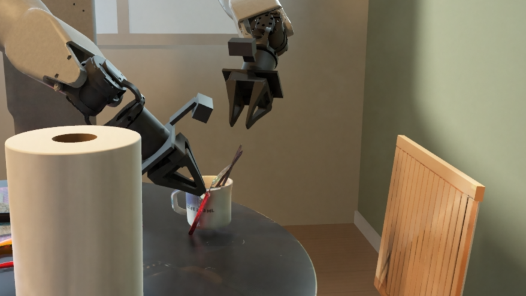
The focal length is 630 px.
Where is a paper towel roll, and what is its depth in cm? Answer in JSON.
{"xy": [64, 272], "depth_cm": 57.4}
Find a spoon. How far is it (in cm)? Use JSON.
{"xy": [222, 173], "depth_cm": 94.1}
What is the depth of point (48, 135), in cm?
61.3
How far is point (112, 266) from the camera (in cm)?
59.2
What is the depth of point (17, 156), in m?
0.56
